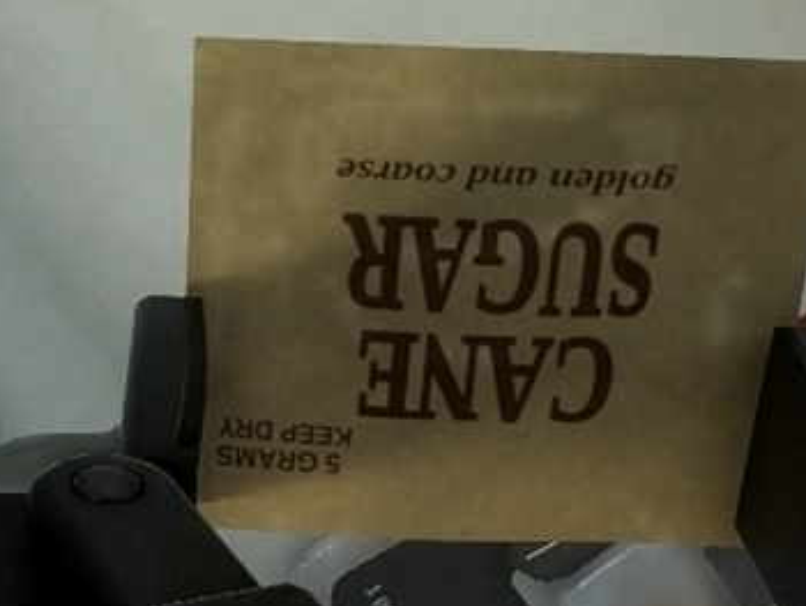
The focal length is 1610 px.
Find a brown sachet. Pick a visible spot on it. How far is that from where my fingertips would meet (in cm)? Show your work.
Where the fingertips would meet: pixel (465, 377), depth ≈ 16.9 cm
Brown sachet: pixel (597, 224), depth ≈ 15.3 cm
Ahead = object depth - fingertip depth = 15.3 - 16.9 = -1.6 cm
Right of the fingertips ≈ 0.9 cm
Down from the fingertips ≈ -1.4 cm
Straight-line distance = sqrt(ahead^2 + right^2 + down^2) = sqrt((-1.6)^2 + 0.9^2 + (-1.4)^2) = 2.3 cm
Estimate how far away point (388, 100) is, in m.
0.151
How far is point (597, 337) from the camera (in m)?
0.157
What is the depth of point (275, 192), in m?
0.154
